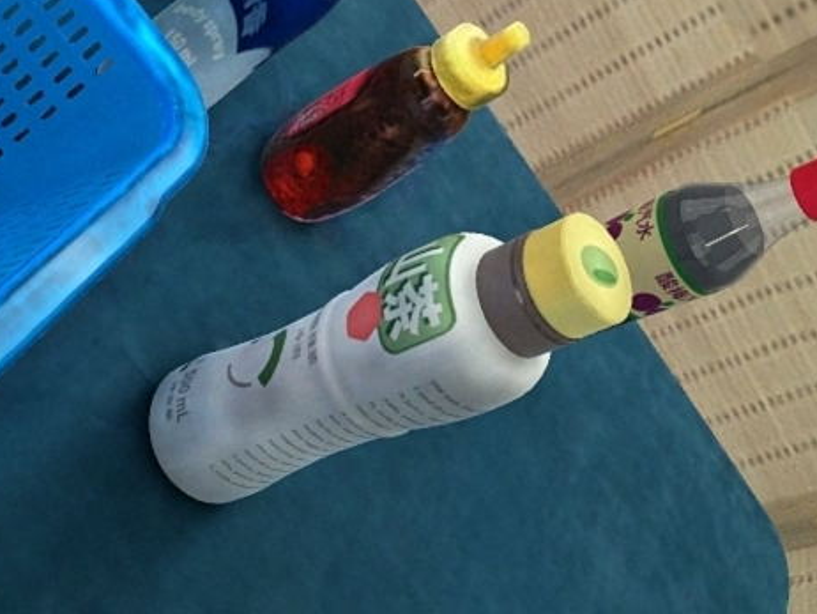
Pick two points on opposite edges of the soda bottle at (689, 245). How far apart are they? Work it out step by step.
True span ≈ 6.1 cm
Edge pixels: (671, 191), (707, 295)
Span in the image = √((707 - 671)² + (295 - 191)²) = 110 px
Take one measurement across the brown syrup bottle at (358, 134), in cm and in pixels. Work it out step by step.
True span ≈ 5.9 cm
Edge pixels: (330, 92), (391, 185)
Span in the image = √((391 - 330)² + (185 - 92)²) = 111 px
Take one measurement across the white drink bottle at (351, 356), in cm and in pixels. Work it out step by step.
True span ≈ 5.7 cm
Edge pixels: (327, 304), (388, 436)
Span in the image = √((388 - 327)² + (436 - 304)²) = 145 px
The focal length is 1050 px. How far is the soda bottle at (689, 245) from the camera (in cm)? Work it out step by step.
Distance = focal length · true span / span in the image = 1050 · 6.1 / 110 = 58.2 cm
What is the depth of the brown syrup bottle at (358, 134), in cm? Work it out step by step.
Distance = focal length · true span / span in the image = 1050 · 5.9 / 111 = 55.8 cm
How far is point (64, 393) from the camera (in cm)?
44.9
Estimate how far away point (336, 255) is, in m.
0.610
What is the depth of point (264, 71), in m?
0.624
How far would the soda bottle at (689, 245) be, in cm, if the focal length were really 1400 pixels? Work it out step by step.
Distance = focal length · true span / span in the image = 1400 · 6.1 / 110 = 77.6 cm
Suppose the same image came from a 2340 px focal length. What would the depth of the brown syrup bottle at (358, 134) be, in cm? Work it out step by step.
Distance = focal length · true span / span in the image = 2340 · 5.9 / 111 = 124.4 cm
